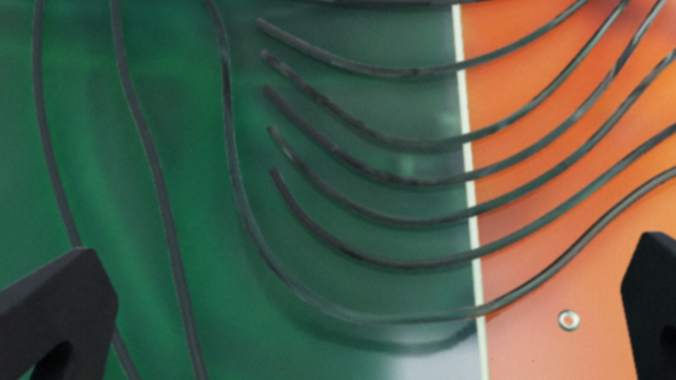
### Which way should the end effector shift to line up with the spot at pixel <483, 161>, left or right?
Right

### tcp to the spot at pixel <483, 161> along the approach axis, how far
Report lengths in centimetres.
11.0 cm

